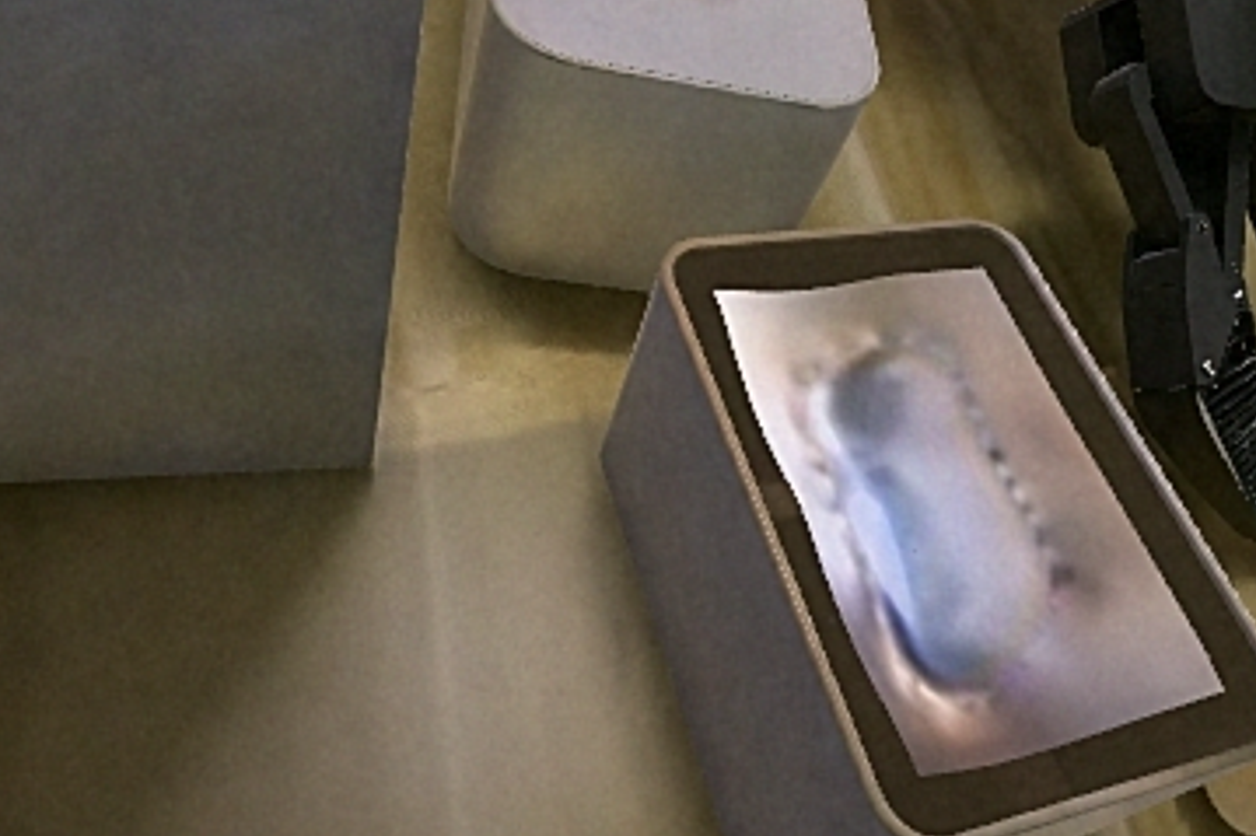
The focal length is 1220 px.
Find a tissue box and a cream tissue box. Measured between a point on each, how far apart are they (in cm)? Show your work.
Tissue box: pixel (914, 505), depth ≈ 26.8 cm
Cream tissue box: pixel (575, 194), depth ≈ 34.6 cm
Offset in the image plane ≈ 11.0 cm
Depth offset = 34.6 - 26.8 = 7.8 cm
Total distance = sqrt(offset in the image plane^2 + depth offset^2) = sqrt(11.0^2 + 7.8^2) = 13.5 cm
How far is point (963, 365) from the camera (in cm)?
29.0
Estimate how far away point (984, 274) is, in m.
0.310
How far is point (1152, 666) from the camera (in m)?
0.253
